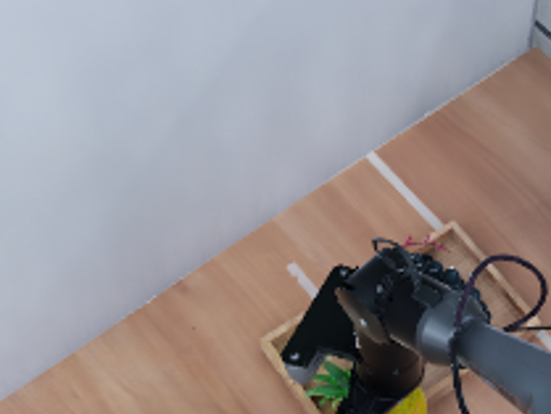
### What's the range from the camera to the surface at (96, 151)? [cm] Reply in plain English.
Depth: 105.9 centimetres.

### What distance is the surface at (304, 265) from the camera at? [cm] Reply in plain English.
Its depth is about 131.2 centimetres.

### What's the as-the-crow-flies distance from the surface at (162, 172) to the surface at (117, 251)? [cm] Reply in plain English.
roughly 10.5 centimetres

